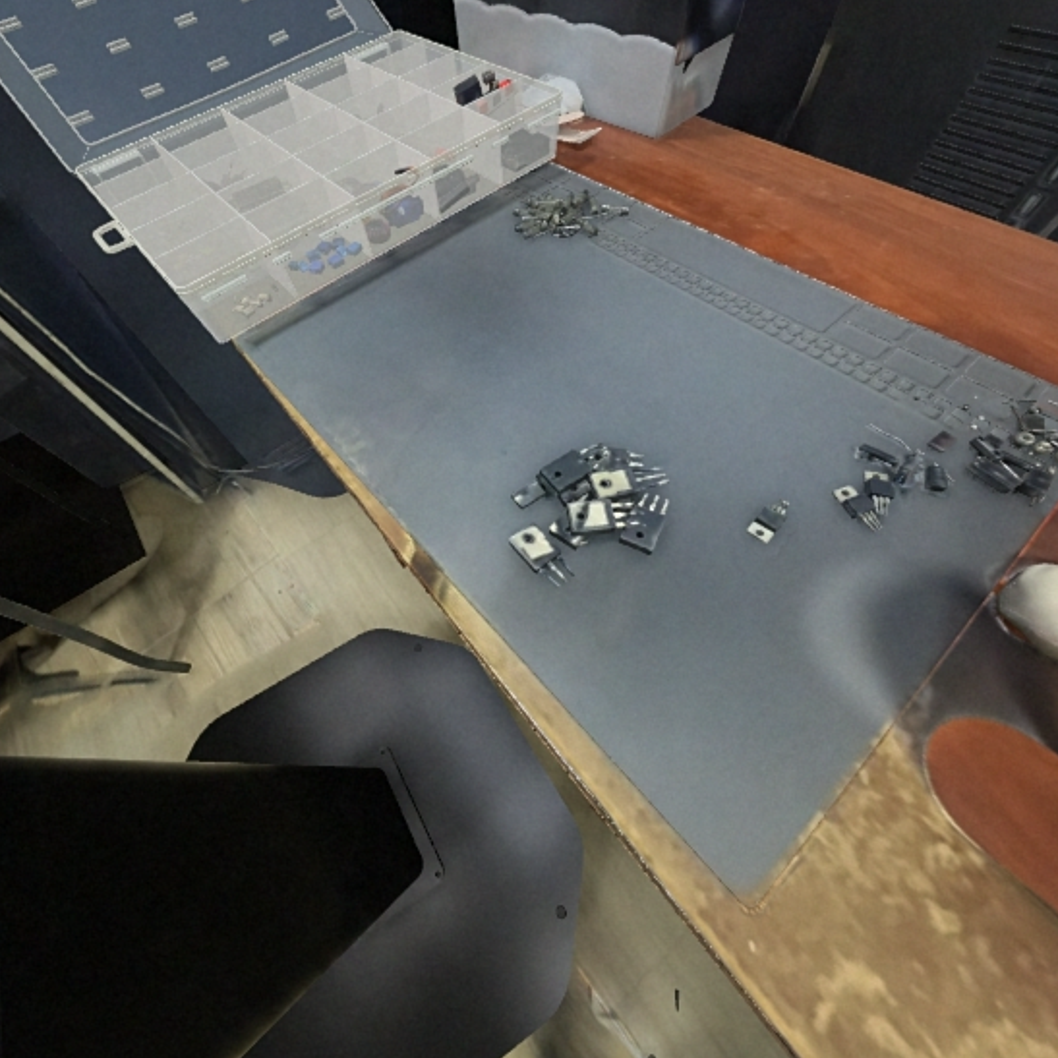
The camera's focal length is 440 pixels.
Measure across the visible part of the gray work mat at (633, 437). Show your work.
Real size ≈ 39.6 cm
Edge pixels: (386, 253), (935, 663)
Size in pixels = sqrt((935 - 386)^2 + (663 - 253)^2) = 685 px
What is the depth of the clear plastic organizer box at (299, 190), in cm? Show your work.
Real size ≈ 34.2 cm
Edge pixels: (145, 256), (549, 84)
Size in pixels = sqrt((549 - 145)^2 + (256 - 84)^2) = 439 px
Distance = focal length * real size / size in pixels = 440 * 34.2 / 439 = 34.3 cm
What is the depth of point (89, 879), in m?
0.17
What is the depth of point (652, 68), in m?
0.35
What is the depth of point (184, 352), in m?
0.94
